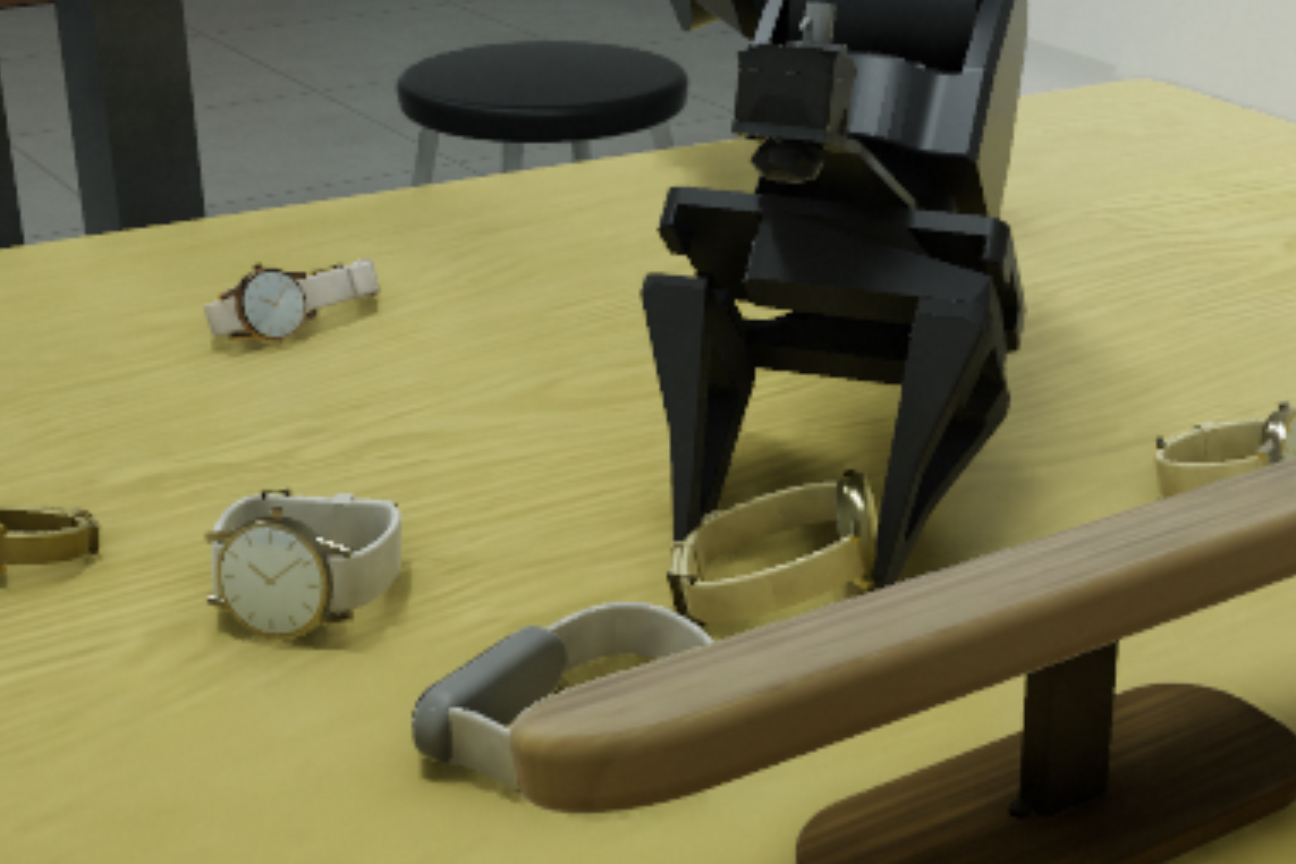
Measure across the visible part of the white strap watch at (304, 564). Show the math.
Real size ≈ 5.0 cm
Opposite edges: (211, 564), (401, 564)
Size in pixels = 401 - 211 = 190 px
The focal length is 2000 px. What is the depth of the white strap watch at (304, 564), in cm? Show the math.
Distance from the camera = focal length · real size / size in pixels = 2000 · 5.0 / 190 = 52.6 cm
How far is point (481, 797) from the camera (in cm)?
46.8
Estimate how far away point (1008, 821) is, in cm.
45.2
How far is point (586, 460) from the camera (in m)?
0.641
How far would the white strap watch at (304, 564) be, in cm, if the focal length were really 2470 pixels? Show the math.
Distance from the camera = focal length · real size / size in pixels = 2470 · 5.0 / 190 = 65.0 cm
